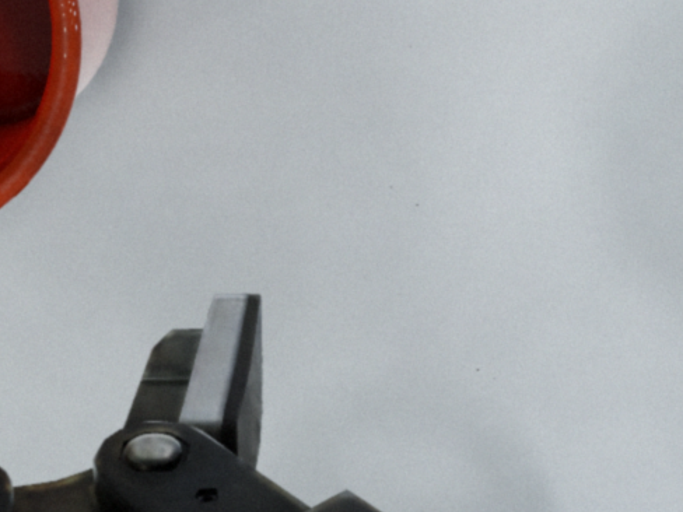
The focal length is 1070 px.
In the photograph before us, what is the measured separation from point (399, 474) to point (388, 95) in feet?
0.387

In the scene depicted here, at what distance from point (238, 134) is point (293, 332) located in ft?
0.201

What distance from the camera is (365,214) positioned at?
11.97 inches

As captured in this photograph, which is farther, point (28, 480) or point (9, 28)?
point (28, 480)

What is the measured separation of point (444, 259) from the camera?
0.310 metres

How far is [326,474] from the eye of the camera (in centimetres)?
33.3

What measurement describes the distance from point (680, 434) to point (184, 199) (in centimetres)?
16.5

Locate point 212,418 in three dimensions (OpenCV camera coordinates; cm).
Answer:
(-1.4, 1.7, 11.7)

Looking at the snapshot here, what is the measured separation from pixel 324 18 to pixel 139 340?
10.8cm

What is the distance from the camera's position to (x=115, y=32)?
0.284m

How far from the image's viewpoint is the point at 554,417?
32.8 centimetres

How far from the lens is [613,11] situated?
0.939 feet

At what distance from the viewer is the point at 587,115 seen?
0.296 metres

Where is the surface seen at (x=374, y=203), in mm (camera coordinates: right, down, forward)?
(9, -15, 303)

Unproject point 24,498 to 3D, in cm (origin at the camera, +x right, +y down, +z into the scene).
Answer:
(-3.2, 2.4, 11.0)

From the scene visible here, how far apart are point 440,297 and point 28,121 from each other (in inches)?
4.94

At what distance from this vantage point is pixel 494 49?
0.947ft

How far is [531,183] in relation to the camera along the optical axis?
0.302 meters
